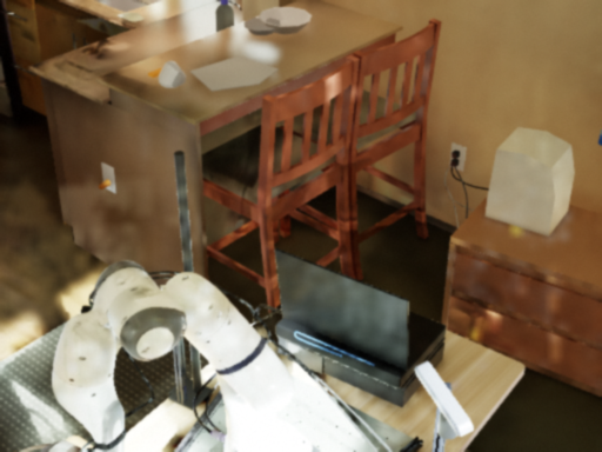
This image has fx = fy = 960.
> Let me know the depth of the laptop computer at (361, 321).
2.33 metres
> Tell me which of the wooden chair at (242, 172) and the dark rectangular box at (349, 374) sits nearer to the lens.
the dark rectangular box
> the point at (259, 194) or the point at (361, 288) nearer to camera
the point at (361, 288)
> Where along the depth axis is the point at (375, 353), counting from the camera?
2.37 metres
